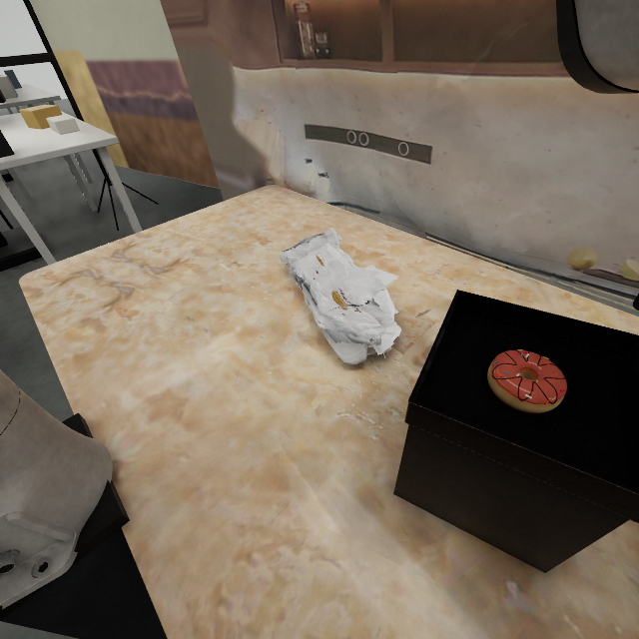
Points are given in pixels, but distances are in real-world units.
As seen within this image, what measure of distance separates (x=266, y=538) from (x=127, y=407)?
0.876 ft

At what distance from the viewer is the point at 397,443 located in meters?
0.41

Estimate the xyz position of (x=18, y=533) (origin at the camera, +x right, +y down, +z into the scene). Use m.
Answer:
(-0.264, 0.188, 0.298)

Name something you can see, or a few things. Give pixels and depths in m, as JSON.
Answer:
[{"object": "white bag", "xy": [347, 324], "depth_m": 0.525}]

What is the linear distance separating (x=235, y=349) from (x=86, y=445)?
22.6 centimetres

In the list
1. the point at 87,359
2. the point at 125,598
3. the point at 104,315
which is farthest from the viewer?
the point at 104,315

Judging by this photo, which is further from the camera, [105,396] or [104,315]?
[104,315]

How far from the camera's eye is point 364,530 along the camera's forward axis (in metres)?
0.34

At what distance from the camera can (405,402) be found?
45.2 centimetres

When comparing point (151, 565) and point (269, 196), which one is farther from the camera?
point (269, 196)

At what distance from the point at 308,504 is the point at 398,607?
0.389 feet

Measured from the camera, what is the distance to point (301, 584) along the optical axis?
0.31 m

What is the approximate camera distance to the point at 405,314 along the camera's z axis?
22.97 inches

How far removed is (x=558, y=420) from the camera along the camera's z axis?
10.25 inches

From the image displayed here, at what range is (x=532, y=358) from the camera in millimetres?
278

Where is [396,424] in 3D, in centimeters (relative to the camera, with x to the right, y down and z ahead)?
(9.8, 13.3, 42.8)

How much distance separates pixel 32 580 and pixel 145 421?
17.8cm

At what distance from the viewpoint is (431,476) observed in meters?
0.30
